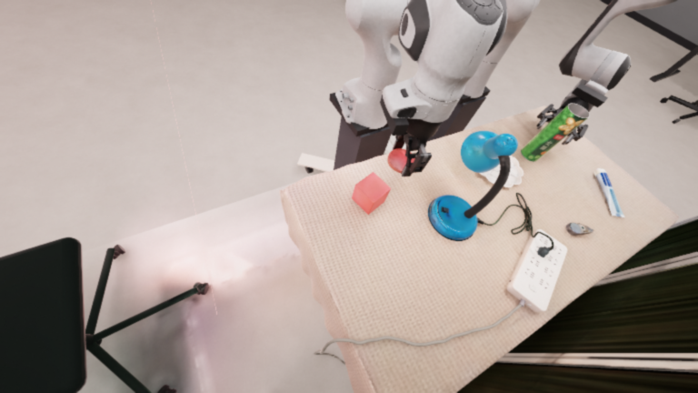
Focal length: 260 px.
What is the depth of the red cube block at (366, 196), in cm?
72.1
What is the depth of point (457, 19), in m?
0.335
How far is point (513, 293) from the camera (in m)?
0.653
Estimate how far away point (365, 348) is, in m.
0.550
